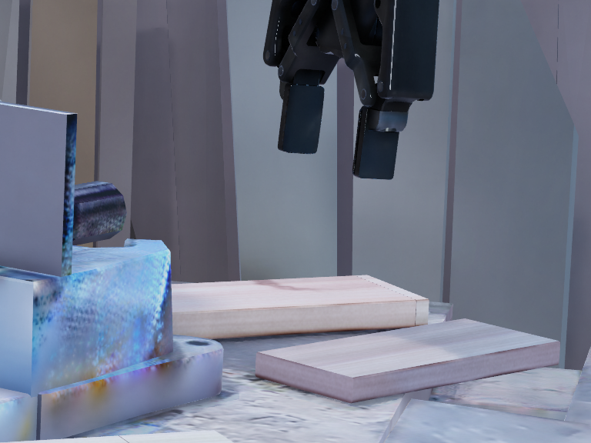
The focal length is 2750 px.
does the wooden block seen at x=264, y=298 sit closer to the lens than the surface at x=479, y=419 does
no
The surface at x=379, y=35 vs the surface at x=586, y=436, which is nearer the lens? Use a full sentence.
Of the two, the surface at x=379, y=35 and the surface at x=586, y=436, the one nearest the camera is the surface at x=586, y=436.
Looking at this photo, what's the depth of the surface at x=95, y=428? Round it. Use a full sentence.
From the look of it, the surface at x=95, y=428 is 1.4m from the camera.
Distance of the surface at x=509, y=363 from the lens? Round it. Use a full sentence.
From where the picture was taken, the surface at x=509, y=363 is about 1.5m away.
Checking: how far is the surface at x=51, y=275 from my camera right now? Round it. Use a full sentence.
Seen from the camera, the surface at x=51, y=275 lies at a depth of 1.3m.
how far away is the surface at x=479, y=419 from the surface at x=379, y=35
Round it. Use a full sentence.
The actual distance between the surface at x=379, y=35 and the surface at x=479, y=419 is close to 0.3m.
please estimate depth for the surface at x=311, y=370
Round it. Use a full sentence.
The camera is separated from the surface at x=311, y=370 by 1.5m.
